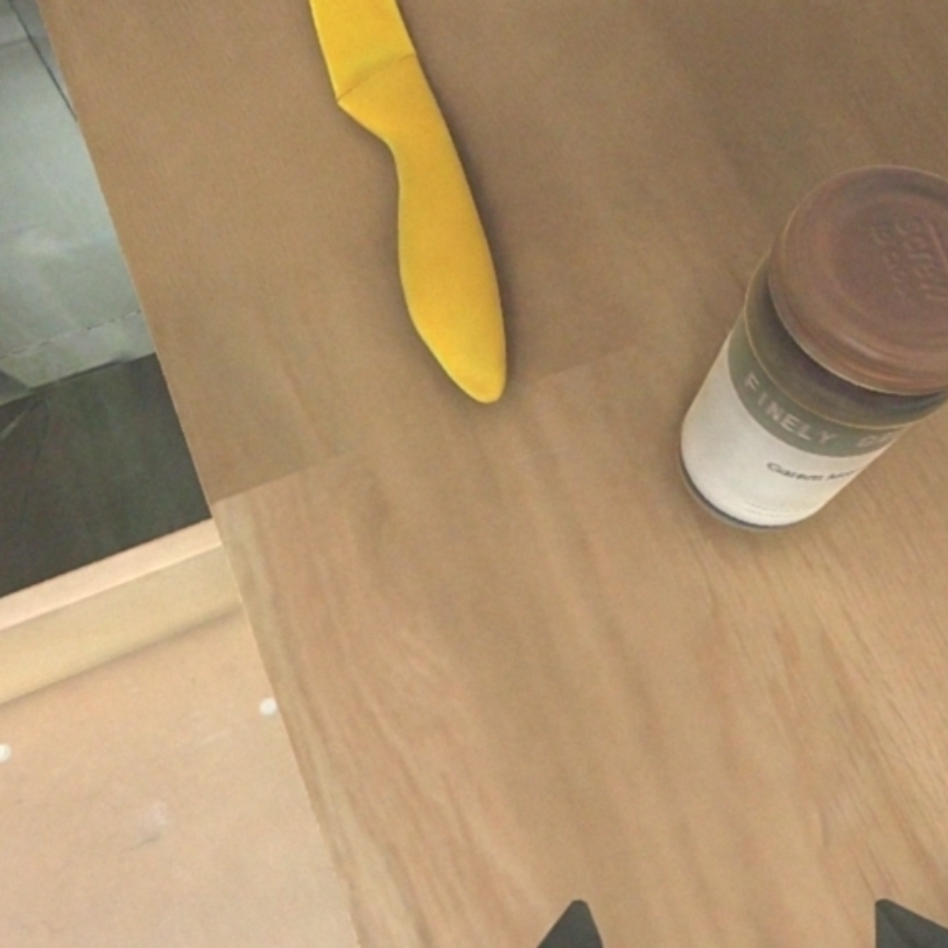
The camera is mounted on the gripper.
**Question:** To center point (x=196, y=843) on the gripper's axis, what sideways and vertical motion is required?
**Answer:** To line the gripper up with point (x=196, y=843) in its own frame, it should move 17.8 centimetres to the left and 7.9 centimetres down.

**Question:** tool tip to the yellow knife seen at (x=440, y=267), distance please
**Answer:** approx 20.7 centimetres

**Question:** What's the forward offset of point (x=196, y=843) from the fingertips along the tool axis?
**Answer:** 28.4 centimetres or so.

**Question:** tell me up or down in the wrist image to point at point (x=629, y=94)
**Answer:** Go up to aim at point (x=629, y=94).

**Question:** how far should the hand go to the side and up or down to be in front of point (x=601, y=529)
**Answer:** Adjust 0.8 centimetres to the left and 6.3 centimetres up.

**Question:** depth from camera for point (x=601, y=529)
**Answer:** Its depth is about 27.0 centimetres.

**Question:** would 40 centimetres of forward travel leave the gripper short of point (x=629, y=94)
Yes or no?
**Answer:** no

